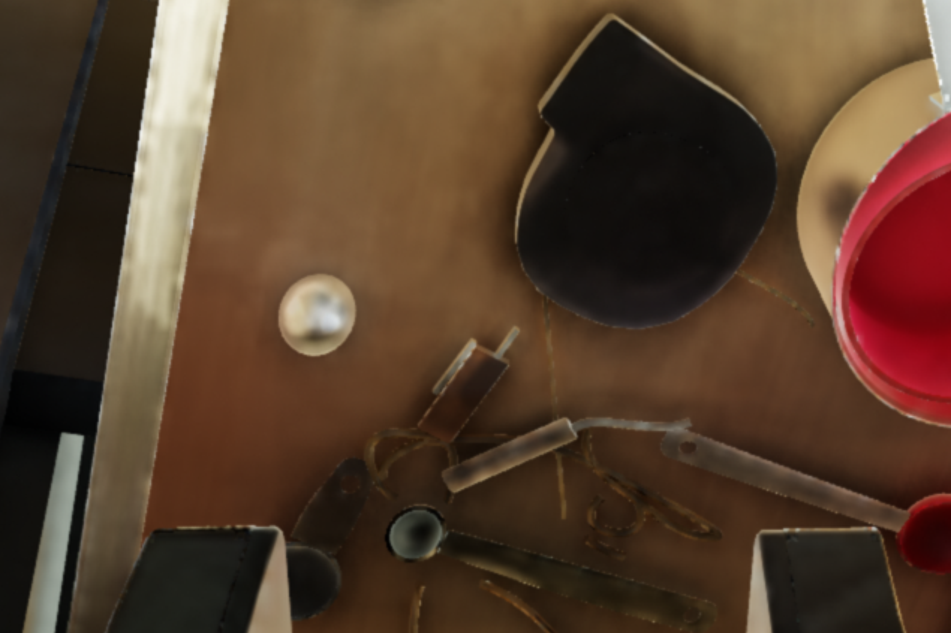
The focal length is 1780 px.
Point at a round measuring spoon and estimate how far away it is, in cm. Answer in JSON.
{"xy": [420, 521], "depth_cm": 49.2}
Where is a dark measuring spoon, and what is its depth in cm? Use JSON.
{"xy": [309, 557], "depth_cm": 49.1}
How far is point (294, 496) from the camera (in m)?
0.48
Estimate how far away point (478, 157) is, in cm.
44.6
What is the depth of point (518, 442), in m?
0.48
